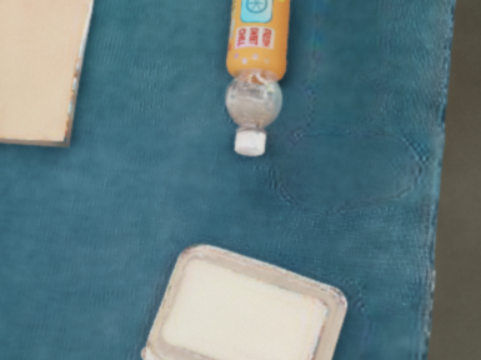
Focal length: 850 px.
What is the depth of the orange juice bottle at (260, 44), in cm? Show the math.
True size ≈ 6.0 cm
Opposite edges: (228, 42), (287, 47)
Apparent size = √((287 - 228)² + (47 - 42)²) = 59 px
Distance = focal length · true size / apparent size = 850 · 6.0 / 59 = 86.4 cm
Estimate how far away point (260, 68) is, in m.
0.852
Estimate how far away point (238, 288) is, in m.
0.786
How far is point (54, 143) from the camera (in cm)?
86.0
